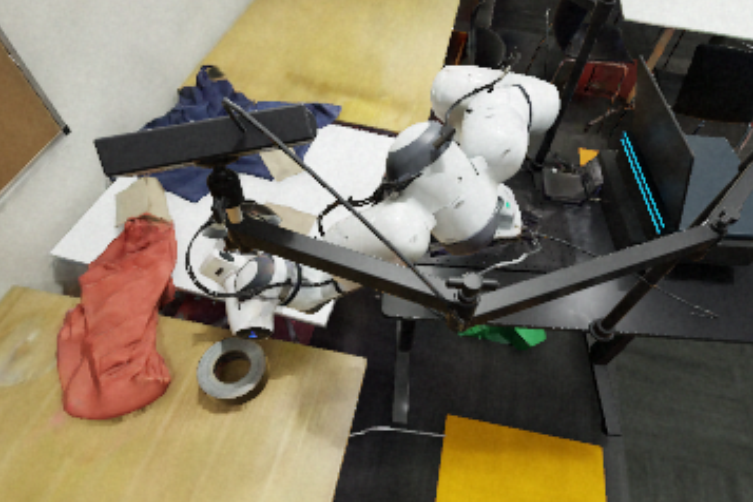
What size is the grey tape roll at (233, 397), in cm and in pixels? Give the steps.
Actual span ≈ 15.6 cm
Edges: (211, 347), (259, 395)
Span in pixels = √((259 − 211)² + (395 − 347)²) = 68 px
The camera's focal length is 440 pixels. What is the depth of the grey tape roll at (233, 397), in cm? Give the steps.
Depth = focal length × actual span ÷ span in pixels = 440 × 15.6 ÷ 68 = 100.9 cm
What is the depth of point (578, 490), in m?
1.59
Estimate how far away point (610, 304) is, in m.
1.09
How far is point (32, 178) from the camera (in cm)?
109.4
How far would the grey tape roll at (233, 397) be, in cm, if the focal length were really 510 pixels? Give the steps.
Depth = focal length × actual span ÷ span in pixels = 510 × 15.6 ÷ 68 = 117.0 cm
